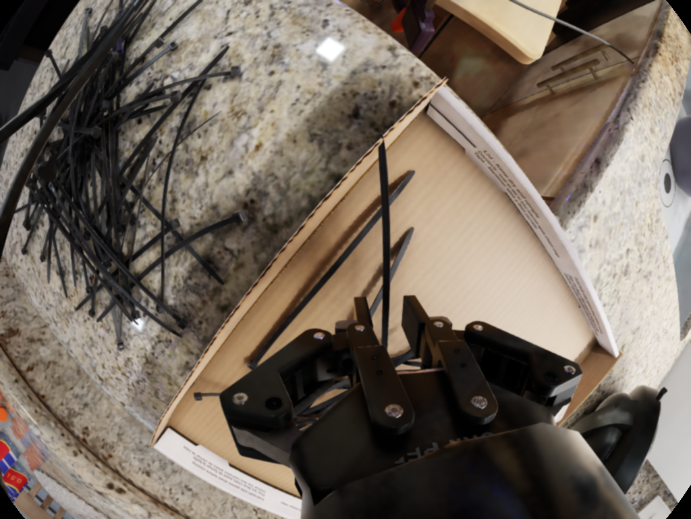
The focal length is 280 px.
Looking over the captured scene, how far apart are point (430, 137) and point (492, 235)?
0.09 metres

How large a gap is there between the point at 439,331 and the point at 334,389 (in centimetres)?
14.4

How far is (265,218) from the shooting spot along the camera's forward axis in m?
0.19

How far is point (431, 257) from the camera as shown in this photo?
199 mm

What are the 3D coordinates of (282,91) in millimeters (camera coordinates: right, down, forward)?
(-44, -116, 171)

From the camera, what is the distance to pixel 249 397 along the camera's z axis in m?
0.08

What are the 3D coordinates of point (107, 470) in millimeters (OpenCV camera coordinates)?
(-249, 220, 162)

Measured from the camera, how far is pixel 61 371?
201mm

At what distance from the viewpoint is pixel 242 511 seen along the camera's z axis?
9.68 inches

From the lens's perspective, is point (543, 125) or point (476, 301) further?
point (543, 125)

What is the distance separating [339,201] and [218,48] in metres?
0.15

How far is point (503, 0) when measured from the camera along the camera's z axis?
0.21 metres

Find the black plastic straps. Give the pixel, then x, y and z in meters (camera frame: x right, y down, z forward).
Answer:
[87, 124], at (-0.204, -0.107, 0.140)

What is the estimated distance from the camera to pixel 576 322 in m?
0.22

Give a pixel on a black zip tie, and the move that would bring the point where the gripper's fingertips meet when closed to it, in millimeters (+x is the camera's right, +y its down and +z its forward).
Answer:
(386,199), offset (-2, -66, -19)

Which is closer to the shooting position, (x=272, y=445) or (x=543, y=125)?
(x=272, y=445)

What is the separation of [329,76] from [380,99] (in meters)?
0.04

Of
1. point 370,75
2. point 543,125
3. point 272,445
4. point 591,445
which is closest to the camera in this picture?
point 272,445

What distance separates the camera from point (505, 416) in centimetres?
6.8
